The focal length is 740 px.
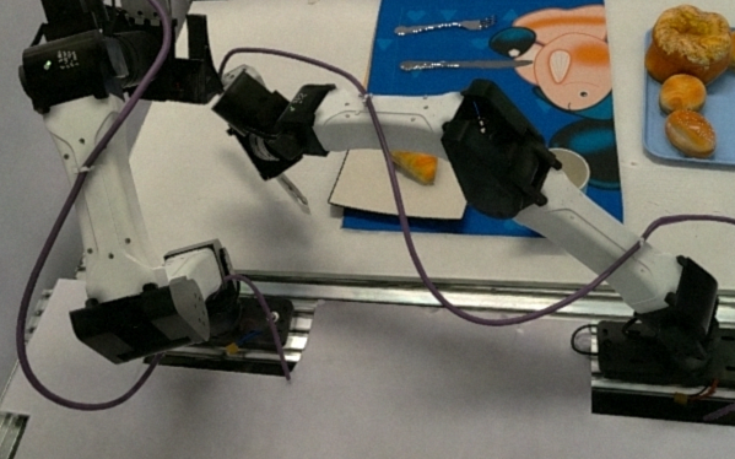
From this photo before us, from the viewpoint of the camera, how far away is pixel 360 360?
3.337ft

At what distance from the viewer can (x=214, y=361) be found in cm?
106.4

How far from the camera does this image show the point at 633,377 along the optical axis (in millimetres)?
951

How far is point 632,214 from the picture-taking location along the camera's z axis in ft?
3.61

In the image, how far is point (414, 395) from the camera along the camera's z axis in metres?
0.98

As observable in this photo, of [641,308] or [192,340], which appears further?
[641,308]

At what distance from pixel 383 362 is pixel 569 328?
0.831 ft

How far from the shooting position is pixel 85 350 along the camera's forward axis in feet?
3.55

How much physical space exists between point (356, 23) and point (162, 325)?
36.74 inches

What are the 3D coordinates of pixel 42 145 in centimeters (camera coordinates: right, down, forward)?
(-51.1, -13.2, 114.0)

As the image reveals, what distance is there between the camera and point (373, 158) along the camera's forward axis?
1214 mm

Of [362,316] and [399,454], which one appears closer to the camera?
[399,454]

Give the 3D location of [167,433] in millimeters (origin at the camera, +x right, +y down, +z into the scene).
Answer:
(-268, 272, 991)

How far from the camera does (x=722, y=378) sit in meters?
0.92

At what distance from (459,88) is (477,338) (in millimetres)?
480

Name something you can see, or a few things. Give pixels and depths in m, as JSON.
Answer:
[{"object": "oval brown bread", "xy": [703, 144], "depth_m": 1.114}, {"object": "small round golden bread", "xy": [684, 86], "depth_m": 1.168}]

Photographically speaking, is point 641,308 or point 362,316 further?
point 362,316

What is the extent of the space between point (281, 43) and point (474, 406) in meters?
0.81
